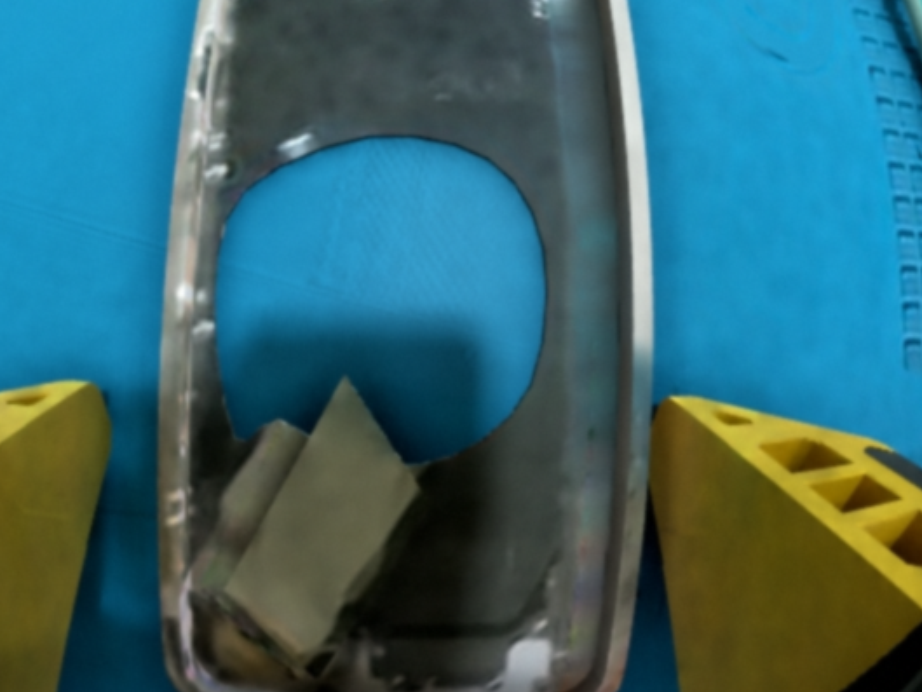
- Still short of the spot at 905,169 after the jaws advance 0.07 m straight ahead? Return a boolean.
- false
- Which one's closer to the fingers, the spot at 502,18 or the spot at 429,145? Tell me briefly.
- Pretty sure it's the spot at 429,145.
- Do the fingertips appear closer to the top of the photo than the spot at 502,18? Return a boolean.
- False.
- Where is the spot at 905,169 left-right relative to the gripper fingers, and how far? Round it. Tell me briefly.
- Estimate: 0.12 m right.
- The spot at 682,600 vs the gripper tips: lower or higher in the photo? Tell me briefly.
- The spot at 682,600 is lower in the photo.
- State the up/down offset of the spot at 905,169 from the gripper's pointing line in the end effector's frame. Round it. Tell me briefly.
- I'd say 0.04 m up.
